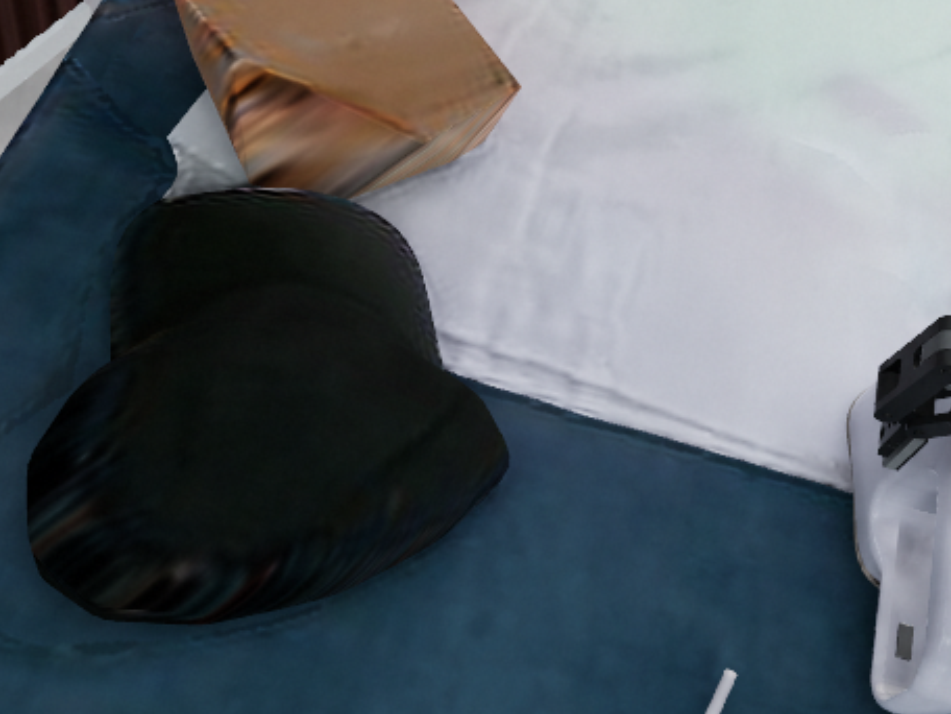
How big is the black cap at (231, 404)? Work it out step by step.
Real size ≈ 21.7 cm
Endpoints: (27, 504), (431, 308)
Size in pixels = √((431 − 27)² + (504 − 308)²) = 449 px
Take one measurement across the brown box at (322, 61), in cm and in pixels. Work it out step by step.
Real size ≈ 13.9 cm
Endpoints: (213, 102), (462, 10)
Size in pixels = √((462 − 213)² + (102 − 10)²) = 265 px
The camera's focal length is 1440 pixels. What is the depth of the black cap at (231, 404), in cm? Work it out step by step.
Distance = focal length × real size ÷ size in pixels = 1440 × 21.7 ÷ 449 = 69.6 cm
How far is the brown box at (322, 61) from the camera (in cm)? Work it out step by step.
Distance = focal length × real size ÷ size in pixels = 1440 × 13.9 ÷ 265 = 75.5 cm
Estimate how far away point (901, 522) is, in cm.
74.3
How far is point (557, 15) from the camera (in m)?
0.863
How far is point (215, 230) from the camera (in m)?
0.719
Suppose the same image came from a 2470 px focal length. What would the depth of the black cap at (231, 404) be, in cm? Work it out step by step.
Distance = focal length × real size ÷ size in pixels = 2470 × 21.7 ÷ 449 = 119.4 cm
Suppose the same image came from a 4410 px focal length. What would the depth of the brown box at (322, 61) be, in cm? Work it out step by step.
Distance = focal length × real size ÷ size in pixels = 4410 × 13.9 ÷ 265 = 231.3 cm
